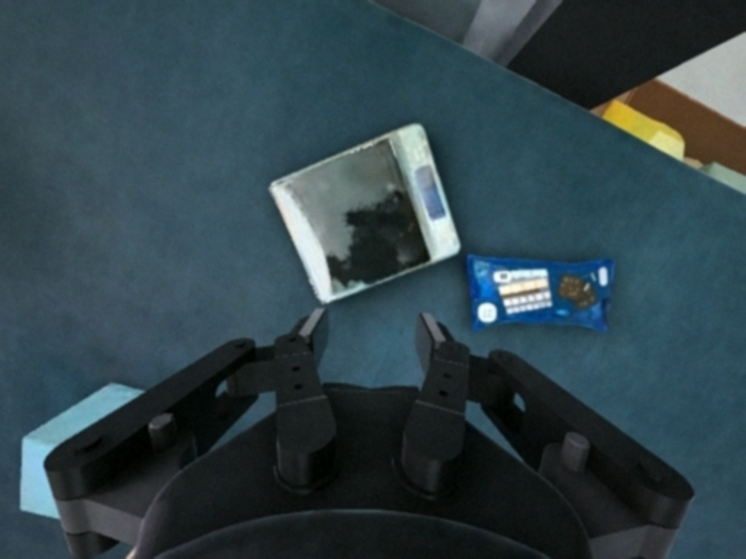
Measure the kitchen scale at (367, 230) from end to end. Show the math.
True size ~ 12.3 cm
Edges: (294, 244), (441, 186)
Apparent size = sqrt((441 - 294)**2 + (244 - 186)**2) = 158 px
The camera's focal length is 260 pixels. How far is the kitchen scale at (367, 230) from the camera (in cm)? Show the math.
Depth = focal length * true size / apparent size = 260 * 12.3 / 158 = 20.2 cm
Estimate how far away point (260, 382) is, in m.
0.103
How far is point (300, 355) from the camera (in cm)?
8.8
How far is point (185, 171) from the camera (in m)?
0.212
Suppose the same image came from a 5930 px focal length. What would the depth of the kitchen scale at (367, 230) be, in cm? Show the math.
Depth = focal length * true size / apparent size = 5930 * 12.3 / 158 = 461.6 cm
